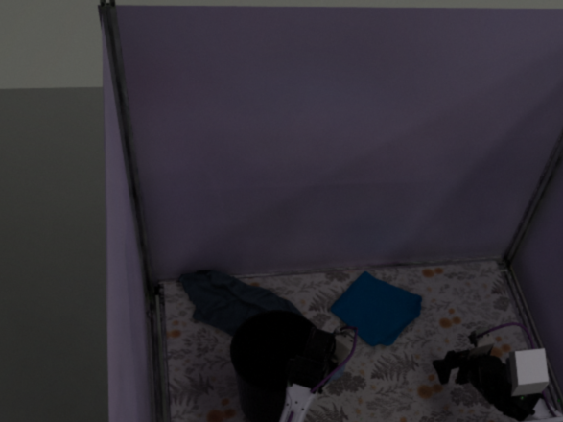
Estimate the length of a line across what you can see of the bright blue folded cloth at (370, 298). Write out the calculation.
Real span ~ 22.4 cm
Opposite edges: (352, 282), (403, 328)
Span in pixels = sqrt((403 - 352)**2 + (328 - 282)**2) = 69 px
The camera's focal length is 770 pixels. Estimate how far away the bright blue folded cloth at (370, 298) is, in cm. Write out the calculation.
Distance from the camera = focal length * real span / span in pixels = 770 * 22.4 / 69 = 250.0 cm
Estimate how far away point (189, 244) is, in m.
2.287
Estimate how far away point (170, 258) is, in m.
2.323
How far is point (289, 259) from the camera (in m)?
2.445
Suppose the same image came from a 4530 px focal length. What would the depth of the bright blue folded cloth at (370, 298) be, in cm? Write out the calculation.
Distance from the camera = focal length * real span / span in pixels = 4530 * 22.4 / 69 = 1470.6 cm
